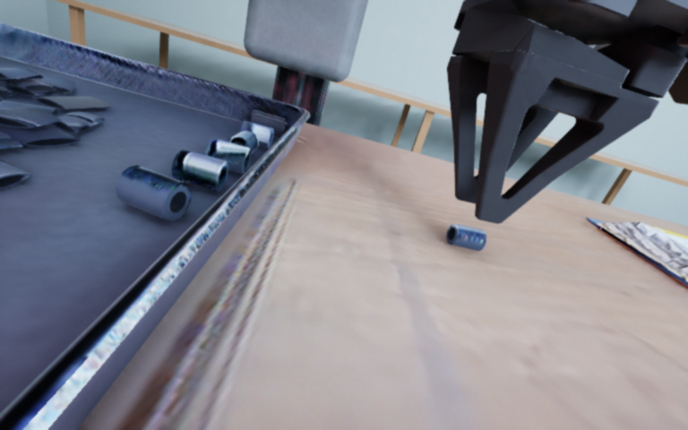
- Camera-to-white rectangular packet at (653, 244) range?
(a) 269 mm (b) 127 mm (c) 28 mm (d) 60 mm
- (a)
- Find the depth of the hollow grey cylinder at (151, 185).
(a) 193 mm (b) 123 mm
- (b)
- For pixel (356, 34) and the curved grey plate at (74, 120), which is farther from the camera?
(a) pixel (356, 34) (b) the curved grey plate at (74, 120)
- (a)
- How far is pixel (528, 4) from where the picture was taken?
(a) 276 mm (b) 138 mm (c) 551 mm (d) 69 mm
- (b)
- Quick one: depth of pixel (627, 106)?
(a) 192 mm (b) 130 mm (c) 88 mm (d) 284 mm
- (b)
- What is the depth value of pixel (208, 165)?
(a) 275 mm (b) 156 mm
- (b)
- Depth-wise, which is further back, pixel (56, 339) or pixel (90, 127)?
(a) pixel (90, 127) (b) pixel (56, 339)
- (a)
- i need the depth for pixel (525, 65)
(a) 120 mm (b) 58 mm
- (a)
